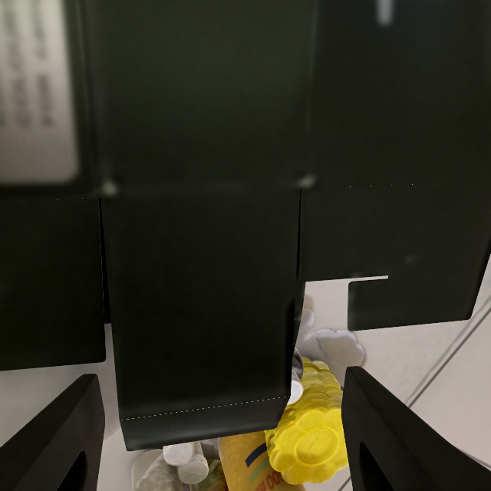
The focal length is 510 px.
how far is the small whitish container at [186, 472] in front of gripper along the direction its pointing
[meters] Roughly 0.245 m.
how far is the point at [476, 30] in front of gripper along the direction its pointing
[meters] Roughly 0.007 m.
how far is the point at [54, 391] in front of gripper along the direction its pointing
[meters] Roughly 0.011 m.
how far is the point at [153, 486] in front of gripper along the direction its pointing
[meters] Roughly 0.228 m.
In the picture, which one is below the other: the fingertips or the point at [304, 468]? The point at [304, 468] appears below the fingertips in the picture.
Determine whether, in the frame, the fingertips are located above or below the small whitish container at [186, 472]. In the frame, the fingertips are above the small whitish container at [186, 472].
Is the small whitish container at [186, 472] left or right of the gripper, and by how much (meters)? For the small whitish container at [186, 472]: 0.042 m to the left.
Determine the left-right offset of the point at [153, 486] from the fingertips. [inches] That's 2.8 in to the left.
